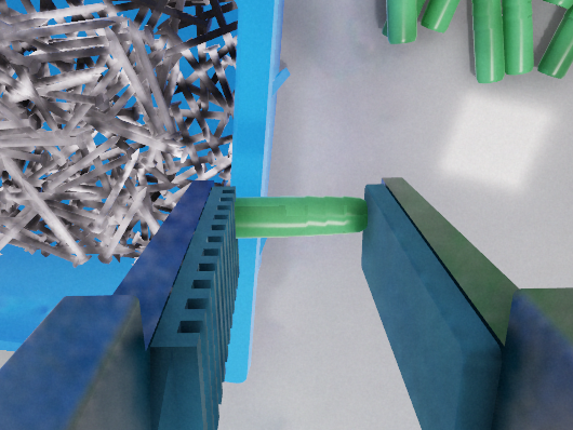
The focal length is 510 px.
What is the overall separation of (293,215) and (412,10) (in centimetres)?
6.6

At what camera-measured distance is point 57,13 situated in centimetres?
13.2

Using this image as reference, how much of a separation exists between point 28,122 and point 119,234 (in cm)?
3.9

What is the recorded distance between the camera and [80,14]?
5.32 inches

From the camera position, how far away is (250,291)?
118mm

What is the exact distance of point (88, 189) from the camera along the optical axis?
14.9cm

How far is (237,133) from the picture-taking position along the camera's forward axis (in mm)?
101

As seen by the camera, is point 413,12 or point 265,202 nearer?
point 265,202

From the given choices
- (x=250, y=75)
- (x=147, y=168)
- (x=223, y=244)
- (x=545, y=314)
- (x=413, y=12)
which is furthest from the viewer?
(x=147, y=168)

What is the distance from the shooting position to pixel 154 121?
13.1 cm

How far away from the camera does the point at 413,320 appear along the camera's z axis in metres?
0.057

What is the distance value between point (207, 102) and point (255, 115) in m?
0.047

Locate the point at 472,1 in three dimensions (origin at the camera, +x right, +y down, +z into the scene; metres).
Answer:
(0.045, -0.051, 0.125)

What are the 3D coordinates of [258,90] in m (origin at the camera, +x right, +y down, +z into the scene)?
(-0.005, -0.024, 0.097)

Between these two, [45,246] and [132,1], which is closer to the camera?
[132,1]

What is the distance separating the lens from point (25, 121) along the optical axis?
13.7cm

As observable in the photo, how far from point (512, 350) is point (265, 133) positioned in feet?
0.231
